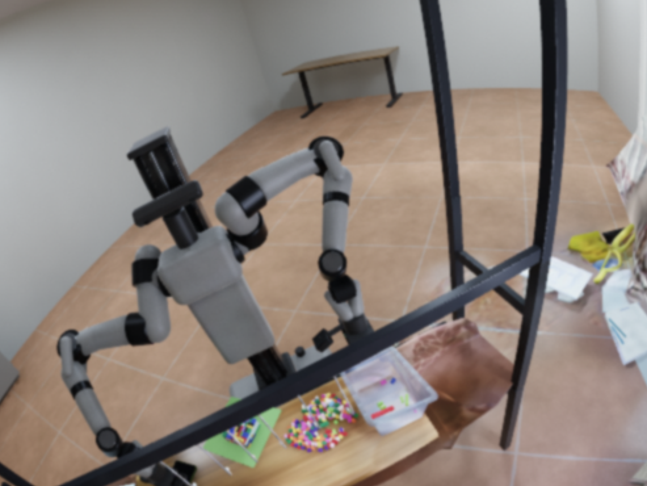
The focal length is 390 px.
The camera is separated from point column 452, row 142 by 0.851 m.
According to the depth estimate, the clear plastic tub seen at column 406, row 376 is 0.942 m from the camera.
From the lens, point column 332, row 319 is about 1.952 m away.
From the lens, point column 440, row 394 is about 0.964 m away.
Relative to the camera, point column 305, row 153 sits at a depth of 0.923 m.
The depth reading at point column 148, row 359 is 2.108 m.
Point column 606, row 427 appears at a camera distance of 1.037 m.
